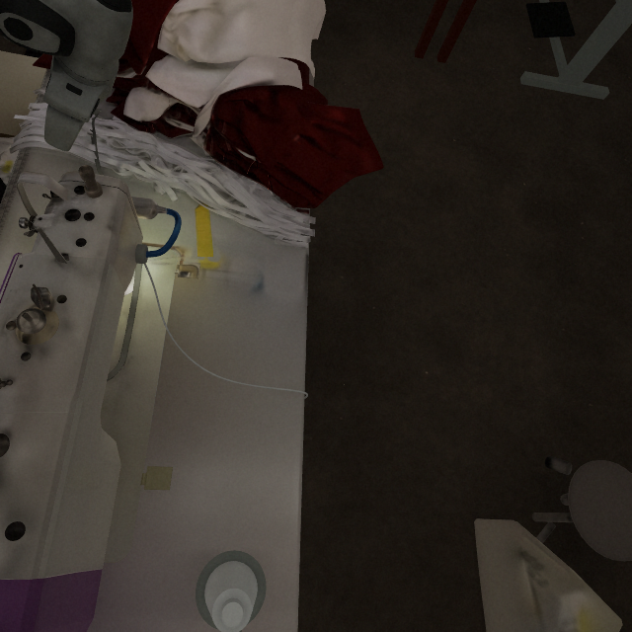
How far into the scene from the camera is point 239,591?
44.1 centimetres

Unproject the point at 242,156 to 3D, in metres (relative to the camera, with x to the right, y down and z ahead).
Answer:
(-0.138, -0.300, 0.836)

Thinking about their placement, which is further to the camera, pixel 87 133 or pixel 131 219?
pixel 87 133

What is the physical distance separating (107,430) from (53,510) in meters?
0.252

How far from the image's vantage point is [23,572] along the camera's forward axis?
390mm

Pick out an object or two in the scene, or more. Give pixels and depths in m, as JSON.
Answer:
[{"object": "loose white strip", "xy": [217, 176], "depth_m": 0.848}, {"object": "yellow tape strip", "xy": [201, 246], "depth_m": 0.804}]

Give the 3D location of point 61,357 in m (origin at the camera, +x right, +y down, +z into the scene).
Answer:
(-0.263, 0.043, 0.459)

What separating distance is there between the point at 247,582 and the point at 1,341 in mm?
364

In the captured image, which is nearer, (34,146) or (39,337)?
(39,337)

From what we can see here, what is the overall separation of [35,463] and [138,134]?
658 millimetres

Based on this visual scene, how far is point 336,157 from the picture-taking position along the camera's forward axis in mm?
871

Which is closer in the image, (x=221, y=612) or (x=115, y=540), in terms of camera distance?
(x=221, y=612)

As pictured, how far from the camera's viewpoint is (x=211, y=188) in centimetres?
83.5

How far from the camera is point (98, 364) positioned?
0.504m

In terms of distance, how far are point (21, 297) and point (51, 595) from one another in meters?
0.301

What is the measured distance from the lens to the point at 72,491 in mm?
456

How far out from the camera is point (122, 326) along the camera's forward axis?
0.724 m

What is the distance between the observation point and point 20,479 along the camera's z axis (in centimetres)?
41.2
